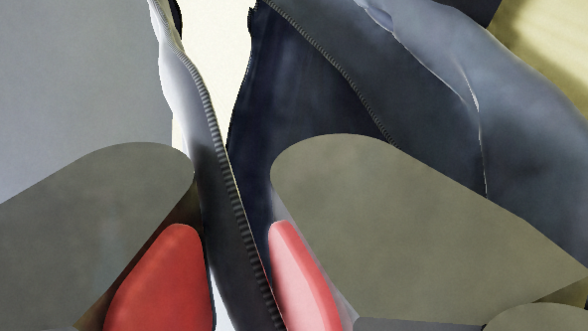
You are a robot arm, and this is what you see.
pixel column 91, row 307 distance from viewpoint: 10.3 cm
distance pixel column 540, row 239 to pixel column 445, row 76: 8.9 cm
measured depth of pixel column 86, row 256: 11.2 cm
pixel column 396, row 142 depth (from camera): 21.8 cm
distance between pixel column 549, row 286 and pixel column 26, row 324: 7.4 cm
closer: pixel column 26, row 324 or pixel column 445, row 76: Pixel column 26, row 324
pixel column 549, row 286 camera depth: 10.2 cm
